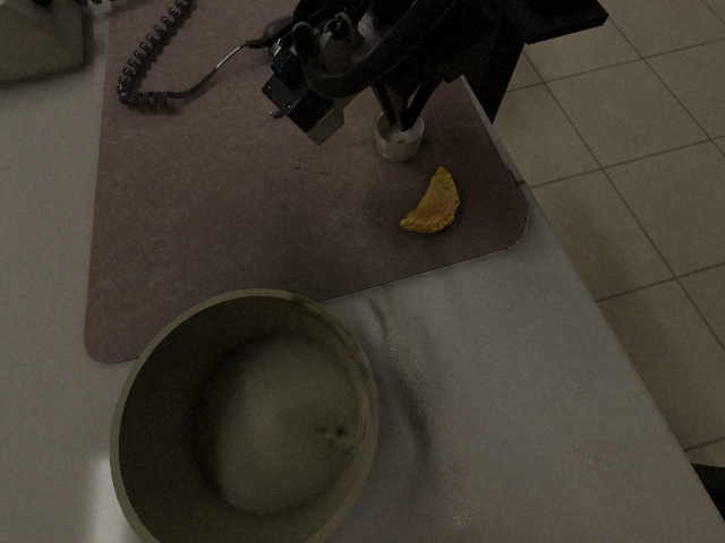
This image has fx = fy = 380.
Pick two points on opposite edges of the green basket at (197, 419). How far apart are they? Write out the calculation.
Real span ~ 15.2 cm
Edges: (113, 415), (379, 415)
Apparent span = 379 - 113 = 266 px
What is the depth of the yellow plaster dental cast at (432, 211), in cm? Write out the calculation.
Real span ~ 5.3 cm
Edges: (419, 231), (454, 182)
Apparent span = sqrt((454 - 419)**2 + (231 - 182)**2) = 60 px
Depth = focal length * real span / apparent span = 380 * 5.3 / 60 = 33.6 cm
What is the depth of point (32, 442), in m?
0.278
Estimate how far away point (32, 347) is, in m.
0.305
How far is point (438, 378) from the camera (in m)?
0.287
